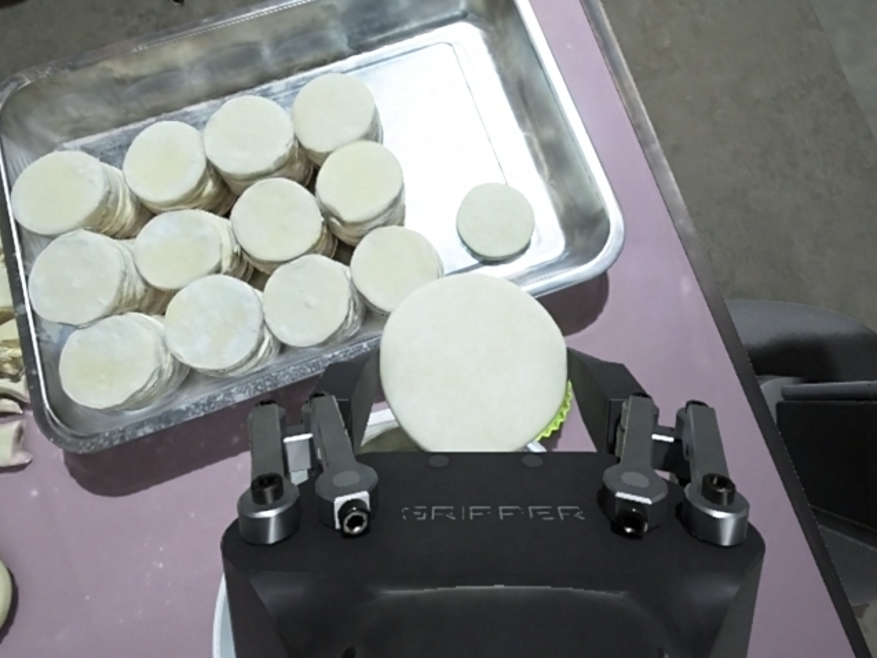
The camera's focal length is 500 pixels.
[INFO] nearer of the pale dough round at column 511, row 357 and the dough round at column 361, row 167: the pale dough round
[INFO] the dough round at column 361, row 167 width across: 7.1 centimeters
